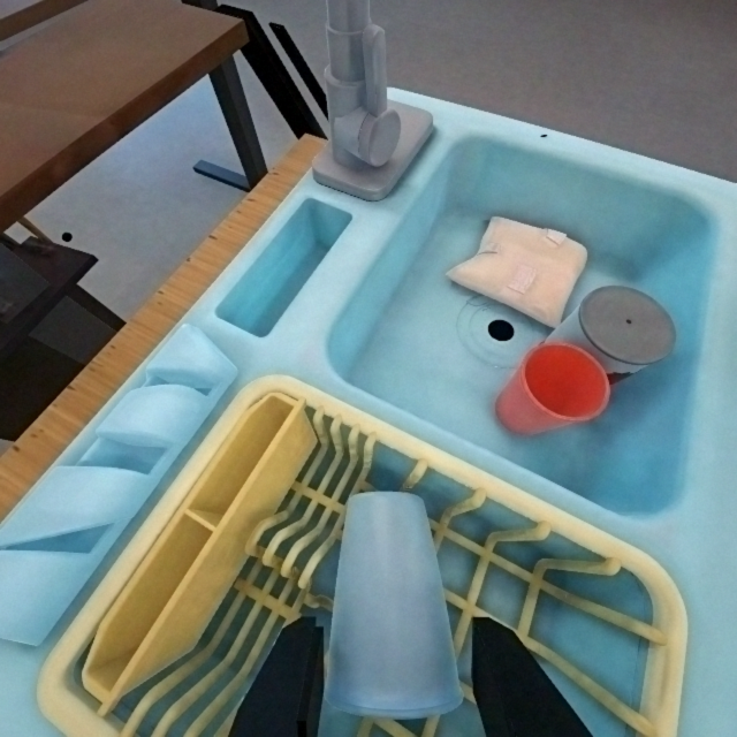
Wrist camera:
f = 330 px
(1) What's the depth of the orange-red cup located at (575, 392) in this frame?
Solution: 18 centimetres
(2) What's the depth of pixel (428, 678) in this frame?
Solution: 11 centimetres
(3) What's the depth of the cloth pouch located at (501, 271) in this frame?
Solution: 23 centimetres
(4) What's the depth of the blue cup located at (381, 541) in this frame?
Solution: 13 centimetres
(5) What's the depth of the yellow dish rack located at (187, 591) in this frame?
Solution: 12 centimetres
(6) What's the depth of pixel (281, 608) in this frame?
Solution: 15 centimetres
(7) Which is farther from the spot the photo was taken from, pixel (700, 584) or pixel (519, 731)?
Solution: Pixel (700, 584)
